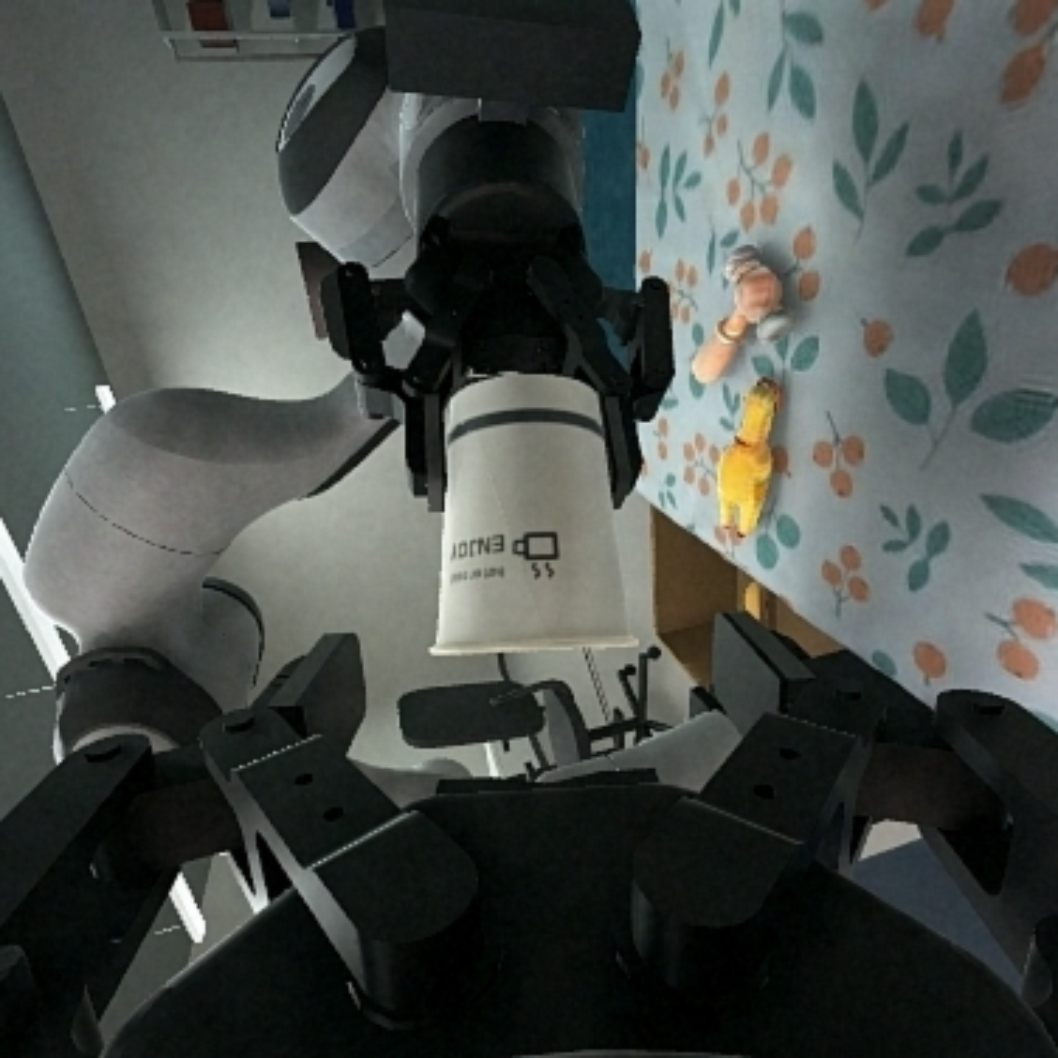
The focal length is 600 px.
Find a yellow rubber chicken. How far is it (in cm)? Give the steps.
Position in the image: (752, 474)
Edges: (738, 503), (763, 377)
Span in the image = √((763 - 738)² + (503 - 377)²) = 128 px
Real span ≈ 10.6 cm
Distance from the camera = focal length · real span / span in the image = 600 · 10.6 / 128 = 49.7 cm
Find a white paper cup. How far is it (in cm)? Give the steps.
Position in the image: (521, 485)
Edges: (521, 374), (534, 649)
Span in the image = √((534 - 521)² + (649 - 374)²) = 275 px
Real span ≈ 8.6 cm
Distance from the camera = focal length · real span / span in the image = 600 · 8.6 / 275 = 18.8 cm
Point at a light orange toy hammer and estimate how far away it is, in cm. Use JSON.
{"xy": [761, 299], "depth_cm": 46.2}
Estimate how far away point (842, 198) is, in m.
0.403
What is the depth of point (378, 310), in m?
0.238
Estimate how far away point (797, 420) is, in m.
0.488
